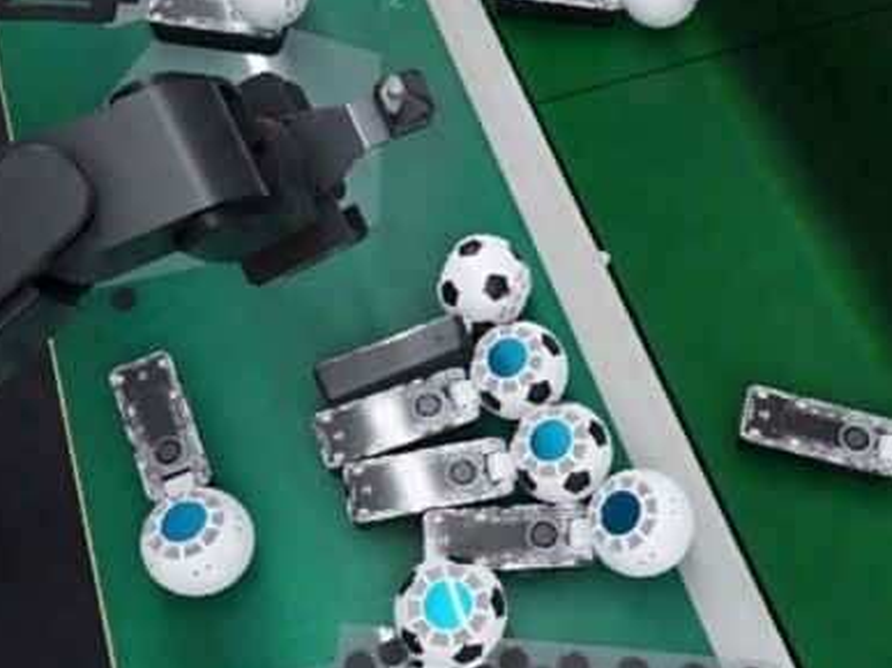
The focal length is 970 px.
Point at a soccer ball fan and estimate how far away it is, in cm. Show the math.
Position in the image: (478, 293)
Opposite edges: (344, 405), (520, 253)
Size in pixels = √((520 − 344)² + (405 − 253)²) = 233 px
Actual size ≈ 15.7 cm
Depth = focal length × actual size / size in pixels = 970 × 15.7 / 233 = 65.4 cm
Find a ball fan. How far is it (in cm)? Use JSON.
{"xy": [155, 399], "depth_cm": 64.2}
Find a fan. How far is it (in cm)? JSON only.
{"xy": [252, 3], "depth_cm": 73.1}
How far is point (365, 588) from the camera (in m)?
0.622
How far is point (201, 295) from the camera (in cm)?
70.8
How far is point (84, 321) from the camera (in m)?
0.697
